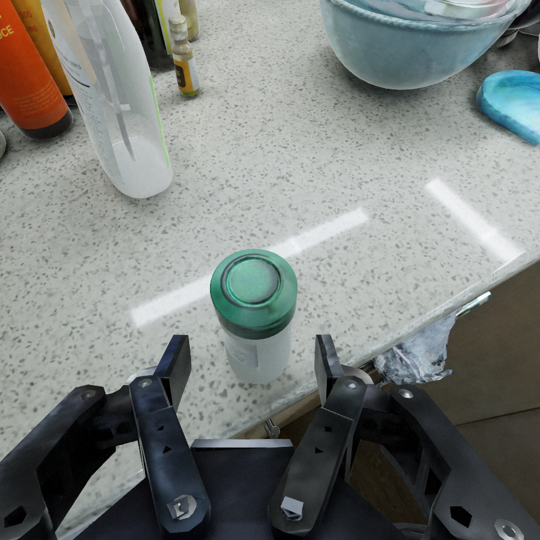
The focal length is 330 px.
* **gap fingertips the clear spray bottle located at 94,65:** 21.5 centimetres
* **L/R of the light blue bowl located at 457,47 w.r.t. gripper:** Right
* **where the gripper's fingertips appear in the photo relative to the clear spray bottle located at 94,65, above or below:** Below
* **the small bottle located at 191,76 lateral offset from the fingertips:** Left: 8.0 centimetres
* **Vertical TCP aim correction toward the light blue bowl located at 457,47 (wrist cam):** Up
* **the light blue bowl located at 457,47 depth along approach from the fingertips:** 21.6 centimetres
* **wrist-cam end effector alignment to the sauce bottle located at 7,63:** Left: 22.6 centimetres, then up: 17.6 centimetres
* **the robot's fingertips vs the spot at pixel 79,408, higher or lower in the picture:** Higher
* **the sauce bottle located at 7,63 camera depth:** 29.8 centimetres
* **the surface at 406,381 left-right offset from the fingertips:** Right: 14.3 centimetres
